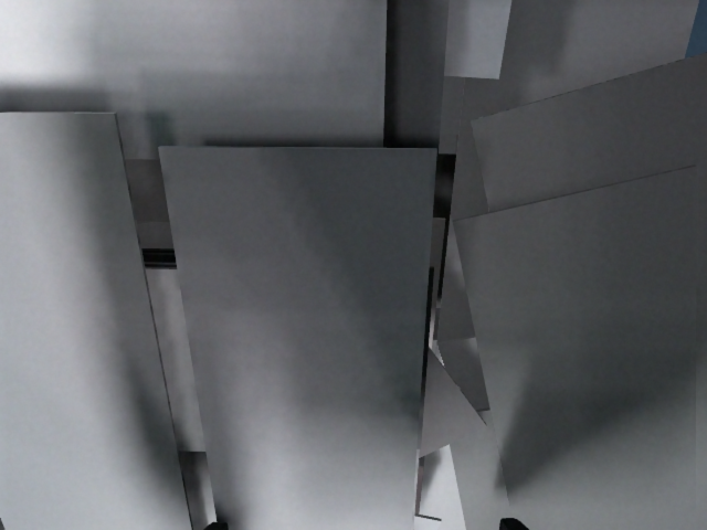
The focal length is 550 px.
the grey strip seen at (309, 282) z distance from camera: 8.0 cm
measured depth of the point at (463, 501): 11.5 cm
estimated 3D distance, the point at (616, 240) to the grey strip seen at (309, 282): 4.8 cm
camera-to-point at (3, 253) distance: 7.9 cm
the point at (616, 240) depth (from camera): 8.7 cm
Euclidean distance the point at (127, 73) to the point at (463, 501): 10.0 cm
